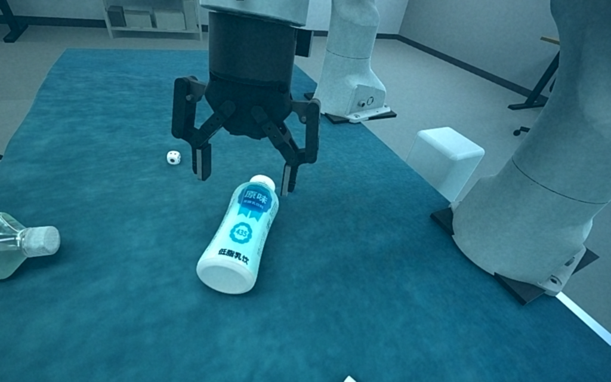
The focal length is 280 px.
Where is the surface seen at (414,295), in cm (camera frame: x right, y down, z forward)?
(14.0, 13.4, 36.0)

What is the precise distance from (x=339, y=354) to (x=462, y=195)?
5.986ft

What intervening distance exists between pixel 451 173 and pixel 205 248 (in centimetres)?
54.0

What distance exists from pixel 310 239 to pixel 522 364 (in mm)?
282

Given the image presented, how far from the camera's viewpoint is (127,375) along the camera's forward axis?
0.844ft

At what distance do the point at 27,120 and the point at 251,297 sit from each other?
574 millimetres

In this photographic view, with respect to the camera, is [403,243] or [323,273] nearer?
[323,273]

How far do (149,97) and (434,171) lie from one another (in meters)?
0.694

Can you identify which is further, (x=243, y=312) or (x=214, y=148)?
(x=214, y=148)

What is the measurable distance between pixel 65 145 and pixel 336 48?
0.568m

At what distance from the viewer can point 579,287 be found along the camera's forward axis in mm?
1370

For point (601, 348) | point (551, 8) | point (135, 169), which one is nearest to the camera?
point (551, 8)

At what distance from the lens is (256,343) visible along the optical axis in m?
0.292

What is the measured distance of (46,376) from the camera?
0.249m

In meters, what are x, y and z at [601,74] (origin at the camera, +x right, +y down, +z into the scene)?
(0.287, -0.113, 0.272)

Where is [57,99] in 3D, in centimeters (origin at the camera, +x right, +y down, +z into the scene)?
(-53.9, -19.8, 60.9)

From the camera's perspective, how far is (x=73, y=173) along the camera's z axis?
445mm

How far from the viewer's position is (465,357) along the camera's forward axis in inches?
12.20

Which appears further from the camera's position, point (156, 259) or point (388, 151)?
point (388, 151)

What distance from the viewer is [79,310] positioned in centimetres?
29.4

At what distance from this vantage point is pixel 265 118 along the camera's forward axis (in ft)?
0.844

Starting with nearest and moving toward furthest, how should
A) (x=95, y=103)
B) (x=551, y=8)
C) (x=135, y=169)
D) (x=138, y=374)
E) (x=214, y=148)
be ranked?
(x=138, y=374) → (x=551, y=8) → (x=135, y=169) → (x=214, y=148) → (x=95, y=103)

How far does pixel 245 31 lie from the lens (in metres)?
0.211
